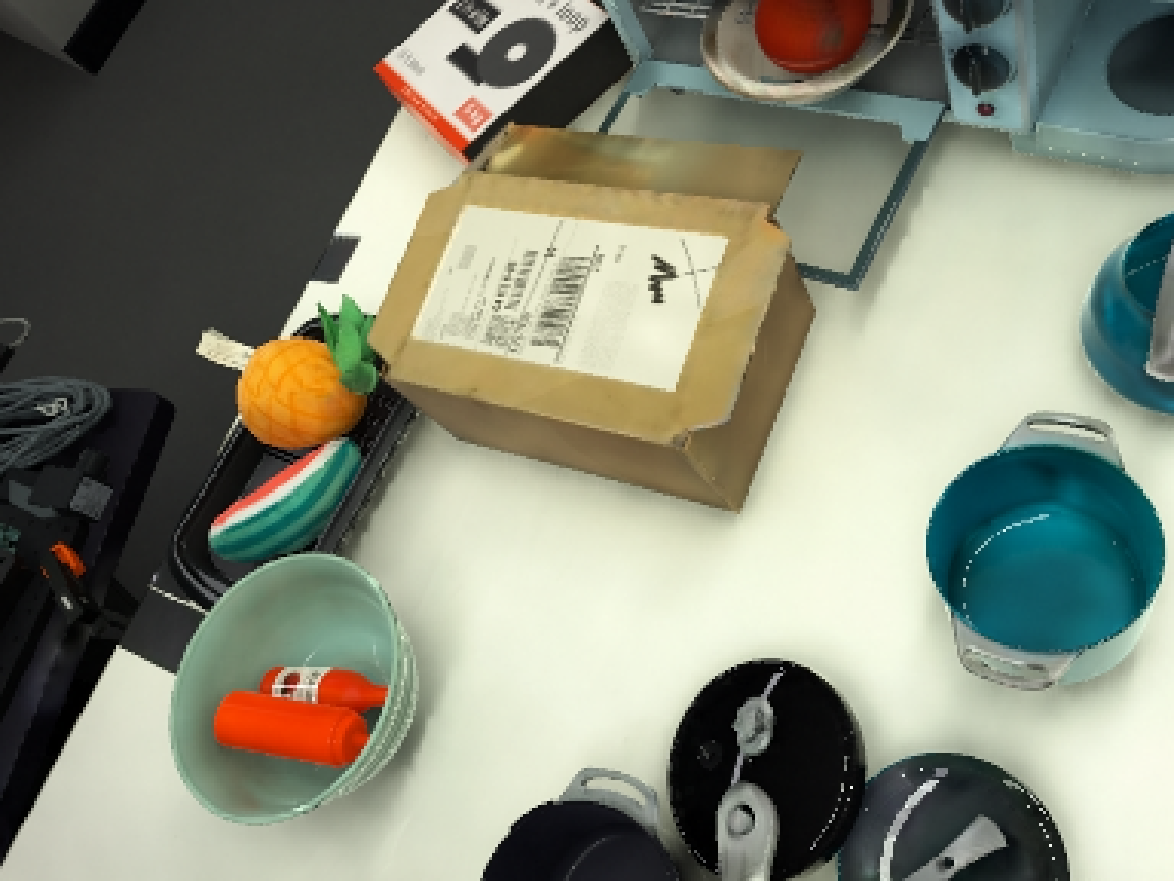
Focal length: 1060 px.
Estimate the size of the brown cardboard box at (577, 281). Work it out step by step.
Real size ≈ 27.9 cm
Edges: (409, 237), (803, 341)
Size in the image = √((803 − 409)² + (341 − 237)²) = 407 px
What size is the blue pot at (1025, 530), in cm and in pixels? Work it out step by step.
Real size ≈ 13.1 cm
Edges: (1007, 438), (1090, 678)
Size in the image = √((1090 − 1007)² + (678 − 438)²) = 254 px
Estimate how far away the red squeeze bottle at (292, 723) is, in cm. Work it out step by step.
Real size ≈ 3.5 cm
Edges: (286, 758), (296, 700)
Size in the image = √((296 − 286)² + (758 − 700)²) = 59 px
Distance = focal length × real size / size in the image = 1060 × 3.5 / 59 = 62.9 cm
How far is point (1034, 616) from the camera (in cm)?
59.6
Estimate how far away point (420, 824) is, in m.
0.676
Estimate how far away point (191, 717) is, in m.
0.680
